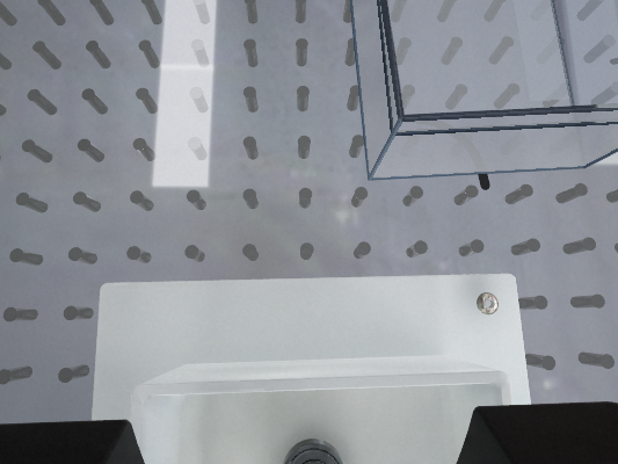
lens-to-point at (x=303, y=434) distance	16.8 centimetres
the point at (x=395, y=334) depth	17.7 centimetres
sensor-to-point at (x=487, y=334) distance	17.8 centimetres
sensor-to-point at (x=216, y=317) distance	17.6 centimetres
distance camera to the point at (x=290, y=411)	17.0 centimetres
